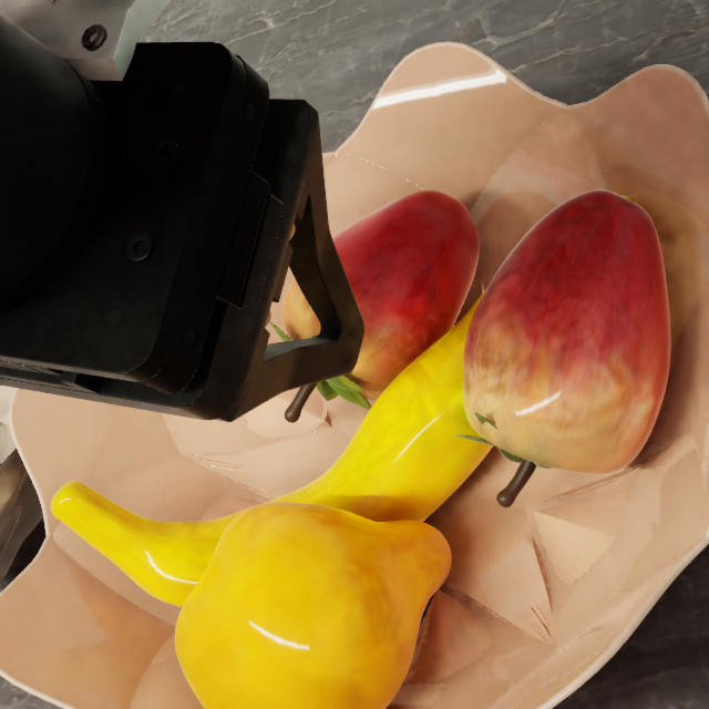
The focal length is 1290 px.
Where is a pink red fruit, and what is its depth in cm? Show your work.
Location: (568, 404)
Endpoints: (556, 468), (582, 192)
Span in the image = √((582 - 556)² + (468 - 192)²) = 277 px
Physical span ≈ 7.5 cm
Depth = focal length × physical span / span in the image = 1290 × 7.5 / 277 = 34.9 cm
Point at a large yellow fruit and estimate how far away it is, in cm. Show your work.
Location: (305, 566)
Endpoints: (183, 605), (426, 605)
Span in the image = 426 - 183 = 243 px
Physical span ≈ 6.4 cm
Depth = focal length × physical span / span in the image = 1290 × 6.4 / 243 = 34.0 cm
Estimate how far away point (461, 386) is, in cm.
37.6
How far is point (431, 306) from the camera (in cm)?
39.3
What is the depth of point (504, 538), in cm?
37.1
